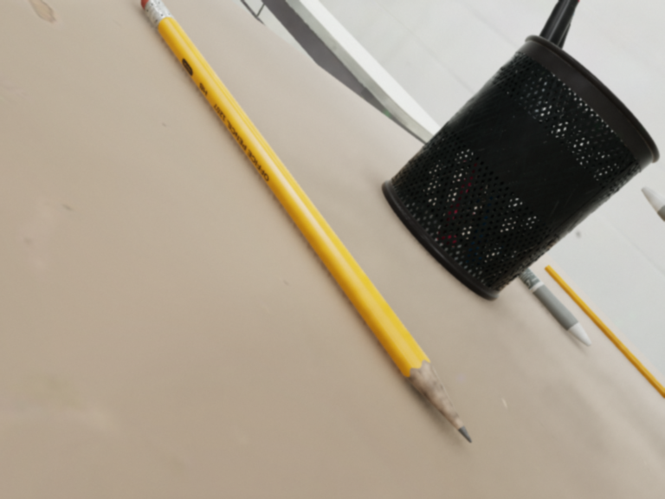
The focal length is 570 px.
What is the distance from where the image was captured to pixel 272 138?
8.17 inches

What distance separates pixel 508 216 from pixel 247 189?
0.450ft

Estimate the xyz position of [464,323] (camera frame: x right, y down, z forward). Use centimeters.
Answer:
(5.0, 2.8, 21.3)

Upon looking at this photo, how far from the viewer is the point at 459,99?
2.050 meters

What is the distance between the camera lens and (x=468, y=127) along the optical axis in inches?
10.06

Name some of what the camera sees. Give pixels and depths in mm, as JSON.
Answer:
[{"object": "pencil", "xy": [388, 324], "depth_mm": 139}, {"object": "black mesh pen holder", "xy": [529, 171], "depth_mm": 240}]

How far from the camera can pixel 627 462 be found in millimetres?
241

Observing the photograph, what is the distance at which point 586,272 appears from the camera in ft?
5.787

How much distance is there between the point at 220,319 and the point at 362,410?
0.112ft

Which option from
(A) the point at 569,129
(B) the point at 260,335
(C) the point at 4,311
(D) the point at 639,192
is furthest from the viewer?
(D) the point at 639,192

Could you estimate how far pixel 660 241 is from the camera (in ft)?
5.483

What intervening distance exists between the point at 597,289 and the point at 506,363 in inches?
66.98

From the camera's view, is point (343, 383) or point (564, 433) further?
point (564, 433)

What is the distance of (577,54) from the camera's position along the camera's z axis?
6.091 feet

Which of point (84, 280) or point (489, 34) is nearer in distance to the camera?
point (84, 280)

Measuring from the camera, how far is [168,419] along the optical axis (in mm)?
73

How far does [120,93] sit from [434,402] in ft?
0.343

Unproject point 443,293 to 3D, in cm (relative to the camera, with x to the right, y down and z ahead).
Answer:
(4.4, 1.7, 22.4)
